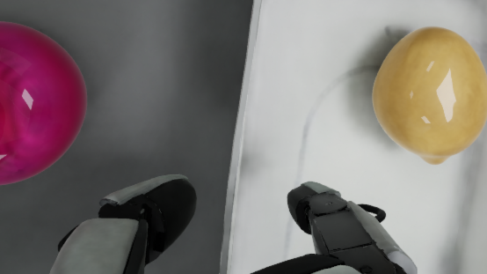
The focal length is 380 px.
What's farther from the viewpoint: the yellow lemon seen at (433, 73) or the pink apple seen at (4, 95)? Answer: the yellow lemon
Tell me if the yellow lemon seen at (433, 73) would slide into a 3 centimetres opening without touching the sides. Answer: no
